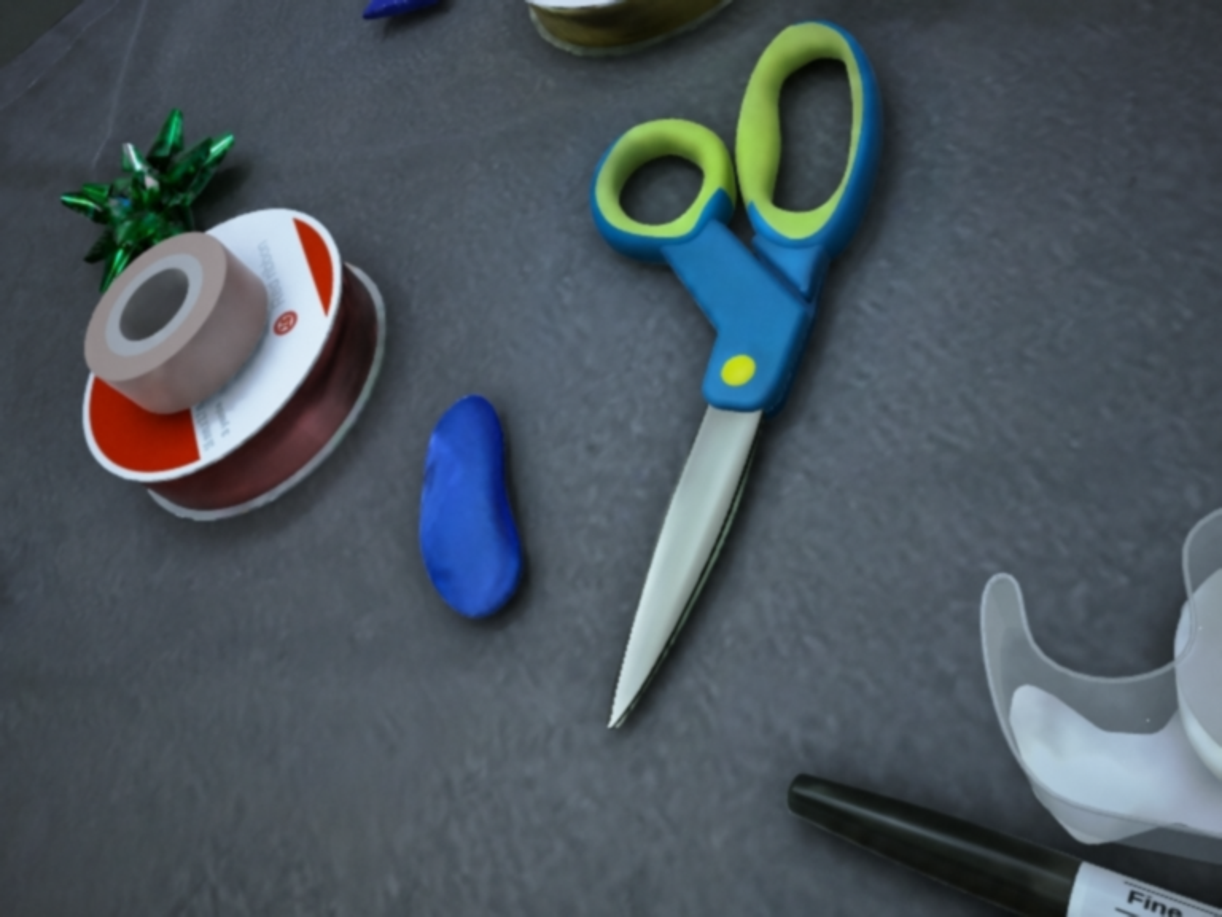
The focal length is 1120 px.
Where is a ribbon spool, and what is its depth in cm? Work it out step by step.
Pixel: (263, 448)
Edge pixels: (148, 489), (340, 256)
Span in the image = √((340 - 148)² + (489 - 256)²) = 302 px
Physical span ≈ 8.8 cm
Distance from the camera = focal length × physical span / span in the image = 1120 × 8.8 / 302 = 32.6 cm
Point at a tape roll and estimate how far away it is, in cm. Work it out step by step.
Pixel: (167, 314)
Edge pixels: (120, 393), (235, 254)
Span in the image = √((235 - 120)² + (393 - 254)²) = 180 px
Physical span ≈ 5.2 cm
Distance from the camera = focal length × physical span / span in the image = 1120 × 5.2 / 180 = 32.4 cm
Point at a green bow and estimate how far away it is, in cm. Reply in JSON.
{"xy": [126, 236], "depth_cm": 40.4}
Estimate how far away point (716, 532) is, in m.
0.26
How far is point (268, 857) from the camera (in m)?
0.28
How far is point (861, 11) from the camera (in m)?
0.33
